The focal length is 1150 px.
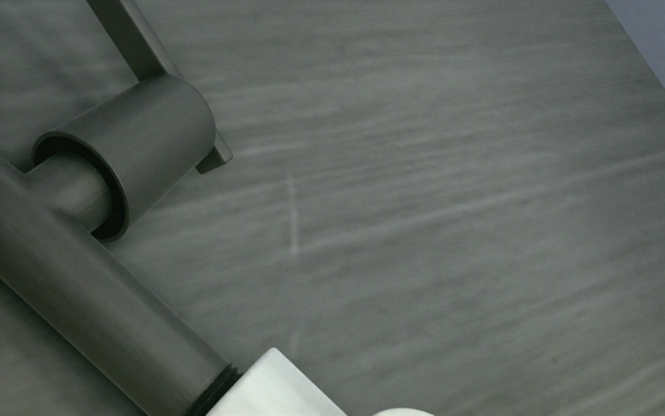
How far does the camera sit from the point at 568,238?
39.3 centimetres

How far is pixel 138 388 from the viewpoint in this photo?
24.0cm

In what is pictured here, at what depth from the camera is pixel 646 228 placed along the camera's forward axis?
42.5 cm

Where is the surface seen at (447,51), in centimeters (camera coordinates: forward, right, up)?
(41.4, 4.1, 5.6)

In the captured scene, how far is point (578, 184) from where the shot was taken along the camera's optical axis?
41.5 cm

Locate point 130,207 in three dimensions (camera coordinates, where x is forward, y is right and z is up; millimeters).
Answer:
(259, -45, 0)

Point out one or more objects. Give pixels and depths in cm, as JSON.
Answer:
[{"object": "dark water faucet", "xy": [67, 273], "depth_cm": 24.0}]

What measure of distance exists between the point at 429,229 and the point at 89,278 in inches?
5.44

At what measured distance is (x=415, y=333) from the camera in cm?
32.4

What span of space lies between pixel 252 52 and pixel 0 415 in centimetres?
15.0

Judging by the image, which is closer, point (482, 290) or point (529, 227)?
point (482, 290)

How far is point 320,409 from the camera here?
0.238 m

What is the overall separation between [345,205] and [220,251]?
5.1cm

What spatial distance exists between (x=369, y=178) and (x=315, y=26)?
5.9 cm

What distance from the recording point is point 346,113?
0.361 meters

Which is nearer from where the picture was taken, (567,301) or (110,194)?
(110,194)

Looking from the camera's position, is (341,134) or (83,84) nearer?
(83,84)

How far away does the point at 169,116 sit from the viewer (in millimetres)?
271
